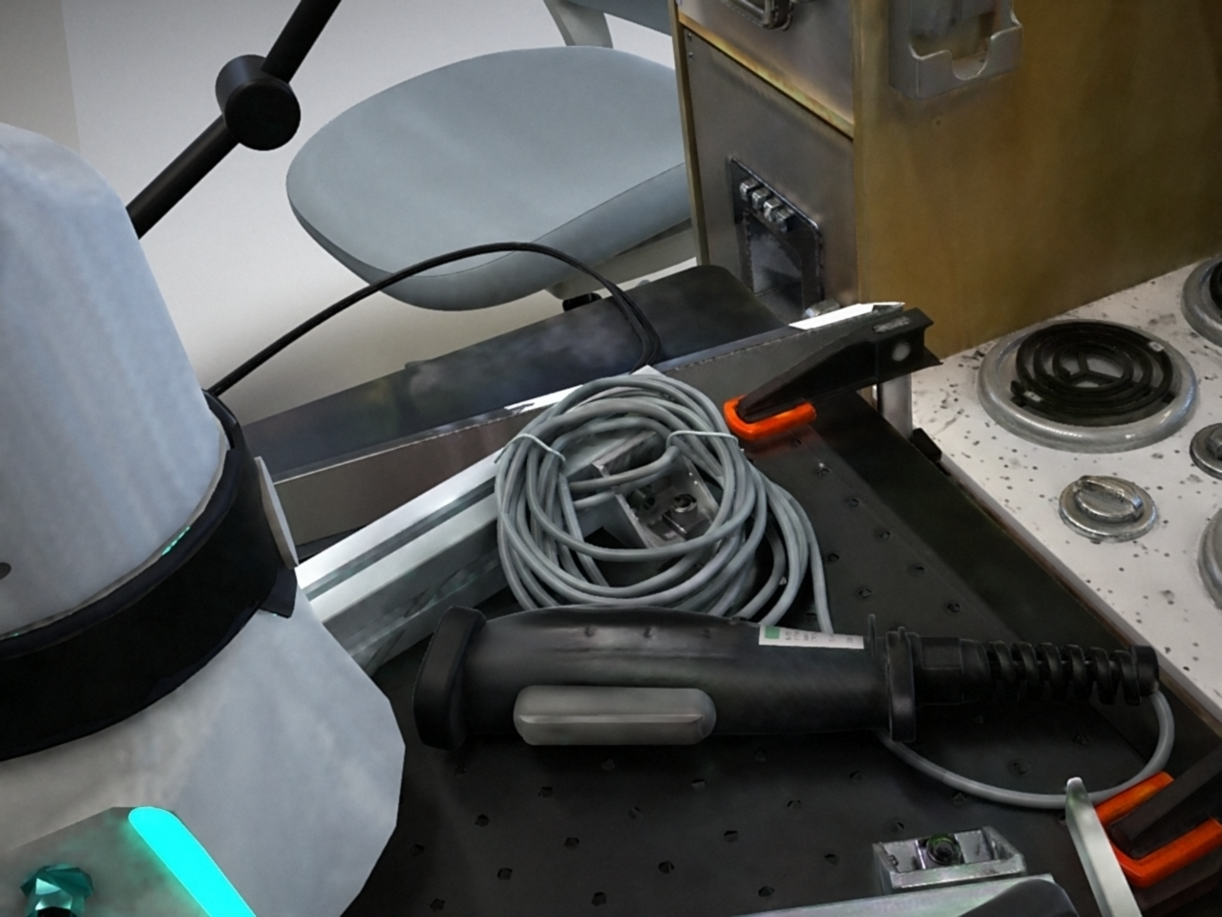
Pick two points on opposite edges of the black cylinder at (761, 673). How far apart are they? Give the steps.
True span ≈ 25.9 cm
Opposite edges: (416, 679), (1158, 668)
Span in the image = √((1158 − 416)² + (679 − 668)²) = 742 px
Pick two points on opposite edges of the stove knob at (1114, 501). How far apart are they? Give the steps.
True span ≈ 3.6 cm
Opposite edges: (1076, 496), (1143, 505)
Span in the image = √((1143 − 1076)² + (505 − 496)²) = 68 px
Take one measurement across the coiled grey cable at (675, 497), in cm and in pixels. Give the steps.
True span ≈ 12.6 cm
Opposite edges: (494, 487), (790, 504)
Span in the image = √((790 − 494)² + (504 − 487)²) = 296 px
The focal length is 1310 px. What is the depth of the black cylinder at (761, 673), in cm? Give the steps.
Distance from the camera = focal length × true span ÷ span in the image = 1310 × 25.9 ÷ 742 = 45.7 cm
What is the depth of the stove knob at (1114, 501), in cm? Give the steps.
Distance from the camera = focal length × true span ÷ span in the image = 1310 × 3.6 ÷ 68 = 69.4 cm
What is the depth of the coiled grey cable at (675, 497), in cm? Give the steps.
Distance from the camera = focal length × true span ÷ span in the image = 1310 × 12.6 ÷ 296 = 55.8 cm
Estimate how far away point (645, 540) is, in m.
0.560
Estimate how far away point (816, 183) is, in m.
0.869
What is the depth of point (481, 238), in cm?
129.5
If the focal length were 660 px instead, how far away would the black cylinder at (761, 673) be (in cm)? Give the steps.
Distance from the camera = focal length × true span ÷ span in the image = 660 × 25.9 ÷ 742 = 23.0 cm
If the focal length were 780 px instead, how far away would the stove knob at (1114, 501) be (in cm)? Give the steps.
Distance from the camera = focal length × true span ÷ span in the image = 780 × 3.6 ÷ 68 = 41.3 cm
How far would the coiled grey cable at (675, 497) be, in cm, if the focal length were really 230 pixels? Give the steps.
Distance from the camera = focal length × true span ÷ span in the image = 230 × 12.6 ÷ 296 = 9.8 cm
